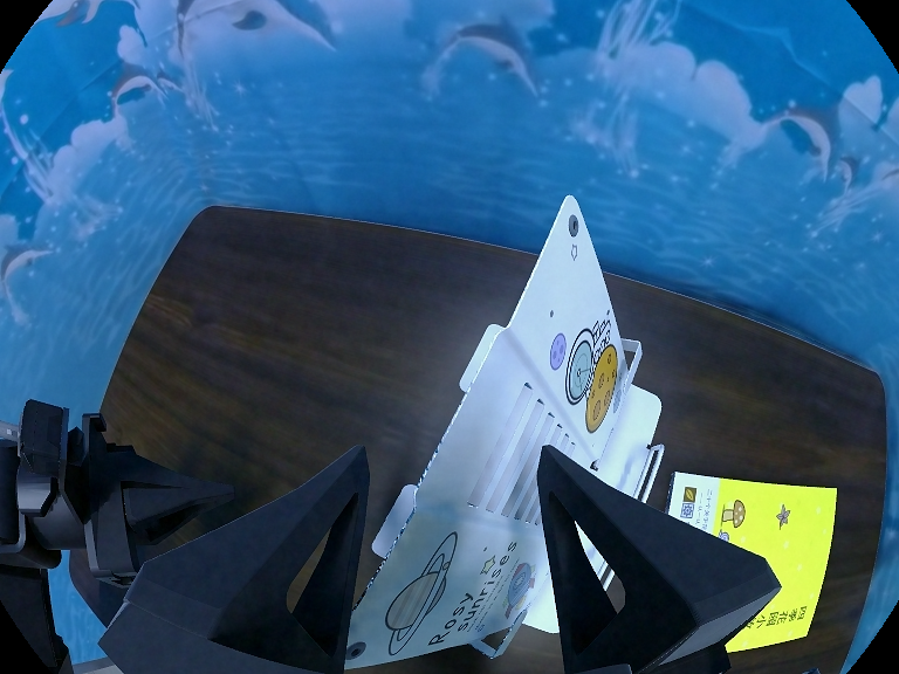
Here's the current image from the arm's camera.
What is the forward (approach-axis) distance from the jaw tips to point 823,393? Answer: 11.1 cm
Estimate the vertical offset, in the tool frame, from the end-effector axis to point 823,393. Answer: down 7.2 cm
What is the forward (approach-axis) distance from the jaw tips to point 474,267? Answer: 23.9 cm
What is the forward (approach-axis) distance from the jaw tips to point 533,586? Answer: 3.2 cm
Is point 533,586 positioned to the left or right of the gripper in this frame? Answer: right
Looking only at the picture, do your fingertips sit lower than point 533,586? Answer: no
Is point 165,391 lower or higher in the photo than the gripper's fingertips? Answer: higher
